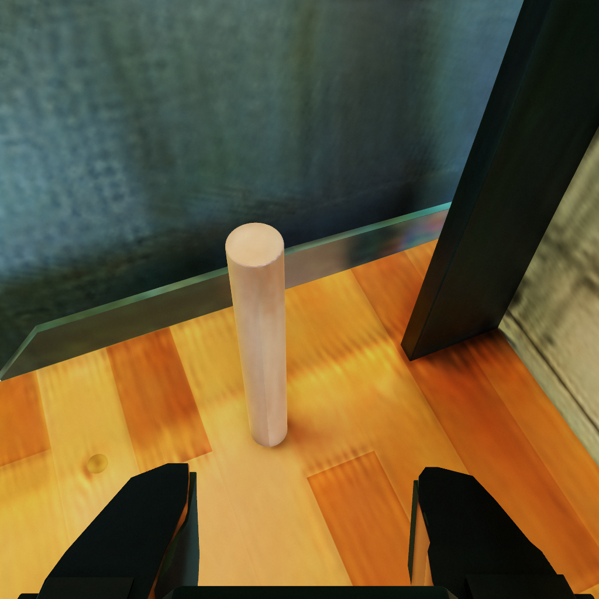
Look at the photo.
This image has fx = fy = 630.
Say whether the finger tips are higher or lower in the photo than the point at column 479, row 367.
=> lower
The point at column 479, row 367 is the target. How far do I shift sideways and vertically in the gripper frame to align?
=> right 78 mm / down 39 mm
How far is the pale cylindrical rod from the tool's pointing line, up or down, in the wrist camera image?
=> up 22 mm
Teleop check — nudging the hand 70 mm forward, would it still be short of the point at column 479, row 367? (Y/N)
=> Y
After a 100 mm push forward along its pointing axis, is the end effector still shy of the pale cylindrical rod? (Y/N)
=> N
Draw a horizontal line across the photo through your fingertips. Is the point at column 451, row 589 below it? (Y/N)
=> Y
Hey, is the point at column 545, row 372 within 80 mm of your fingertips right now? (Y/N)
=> N
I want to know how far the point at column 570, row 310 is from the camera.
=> 235 mm
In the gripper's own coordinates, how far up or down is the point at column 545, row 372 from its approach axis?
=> down 36 mm
